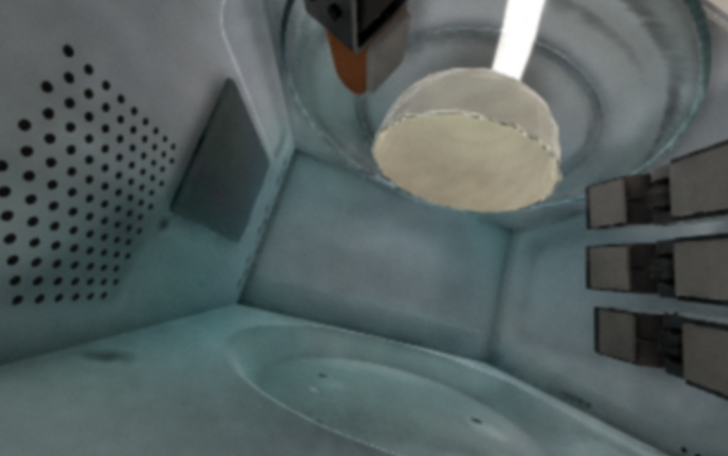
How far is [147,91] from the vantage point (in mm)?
109

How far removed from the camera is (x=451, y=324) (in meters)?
0.31

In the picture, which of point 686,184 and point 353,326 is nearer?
point 686,184

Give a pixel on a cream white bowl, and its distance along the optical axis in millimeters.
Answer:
(442, 155), 197 millimeters

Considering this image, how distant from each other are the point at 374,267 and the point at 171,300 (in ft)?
0.63

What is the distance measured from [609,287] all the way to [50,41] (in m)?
0.24

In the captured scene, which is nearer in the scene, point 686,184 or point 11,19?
point 11,19

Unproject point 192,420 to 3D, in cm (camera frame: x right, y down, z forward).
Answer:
(-4.2, 5.0, 7.5)

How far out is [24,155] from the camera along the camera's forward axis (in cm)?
7.9

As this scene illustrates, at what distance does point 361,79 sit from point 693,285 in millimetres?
174

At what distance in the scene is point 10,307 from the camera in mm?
85

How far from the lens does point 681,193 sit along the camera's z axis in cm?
11.2

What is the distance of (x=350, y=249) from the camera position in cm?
31.9

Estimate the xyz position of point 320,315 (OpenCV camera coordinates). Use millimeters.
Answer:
(-38, 94, 291)

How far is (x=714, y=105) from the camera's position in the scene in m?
0.12

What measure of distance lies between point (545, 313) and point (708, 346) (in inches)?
6.54

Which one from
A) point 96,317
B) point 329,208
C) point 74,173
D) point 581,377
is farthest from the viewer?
point 329,208

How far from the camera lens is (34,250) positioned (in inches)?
3.43
